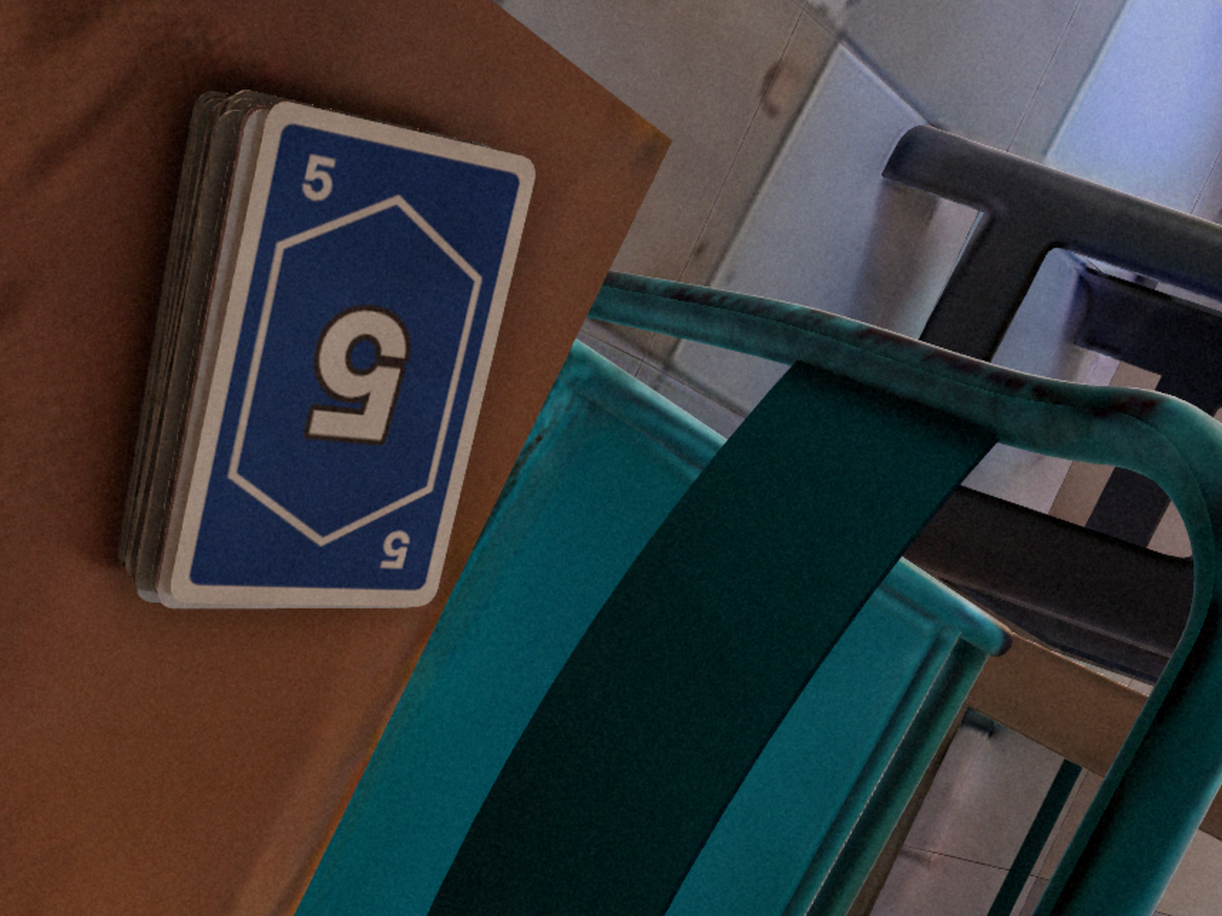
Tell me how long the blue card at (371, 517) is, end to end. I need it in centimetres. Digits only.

8.3

